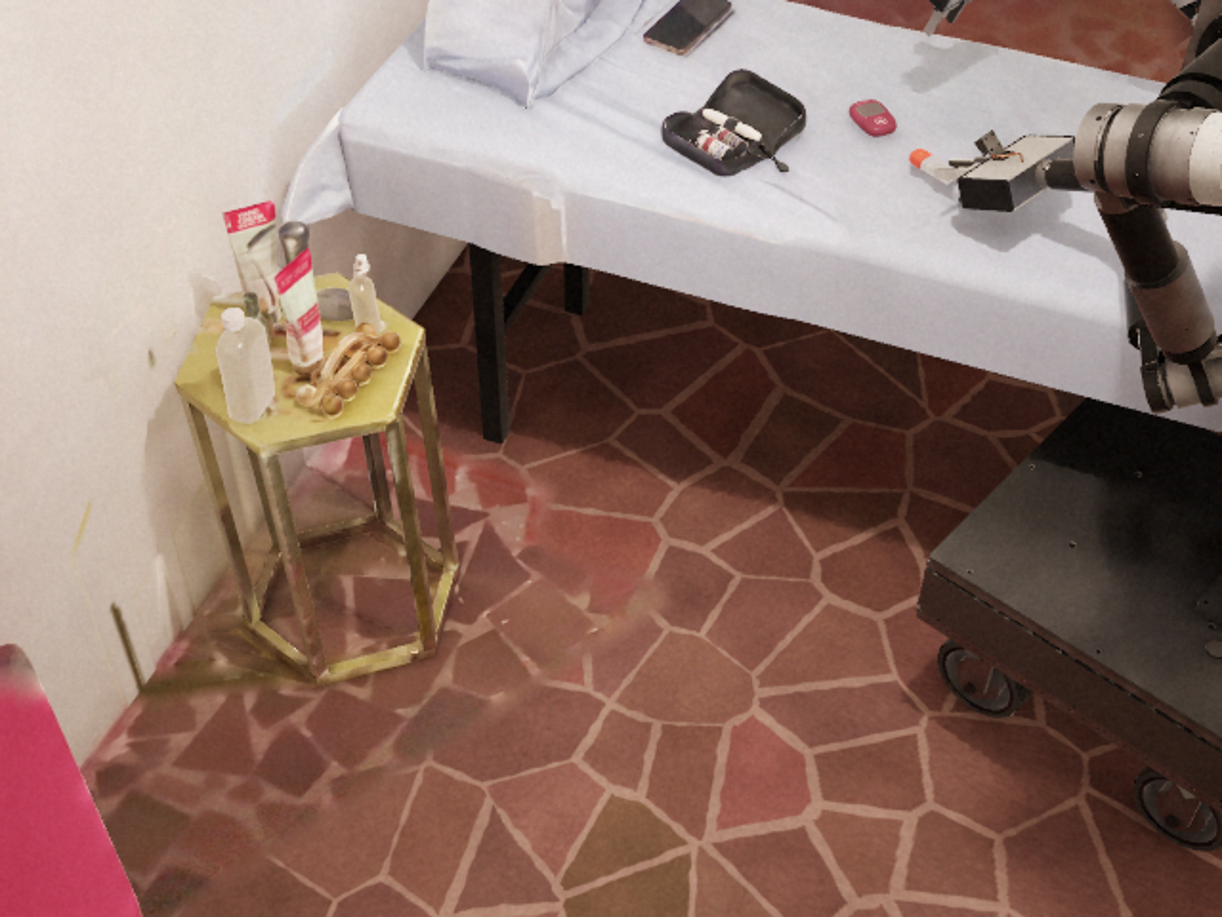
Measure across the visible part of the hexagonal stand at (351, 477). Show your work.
True span ≈ 36.2 cm
Endpoints: (210, 498), (442, 464)
Span in pixels = √((442 - 210)² + (498 - 464)²) = 234 px
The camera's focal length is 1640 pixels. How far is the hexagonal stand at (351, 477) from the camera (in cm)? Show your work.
Depth = focal length × true span / span in pixels = 1640 × 36.2 / 234 = 253.7 cm
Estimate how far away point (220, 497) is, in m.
2.497
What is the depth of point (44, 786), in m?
2.039
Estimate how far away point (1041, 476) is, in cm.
245.2
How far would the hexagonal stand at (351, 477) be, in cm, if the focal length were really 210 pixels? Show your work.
Depth = focal length × true span / span in pixels = 210 × 36.2 / 234 = 32.5 cm
